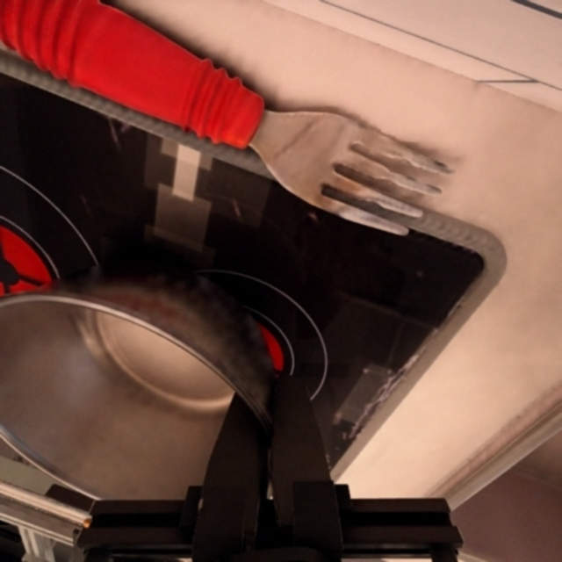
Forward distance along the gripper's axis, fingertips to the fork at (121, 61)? 3 cm.
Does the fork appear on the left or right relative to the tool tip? Left.
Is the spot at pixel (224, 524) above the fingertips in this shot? No.
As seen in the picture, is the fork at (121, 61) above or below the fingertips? Above.
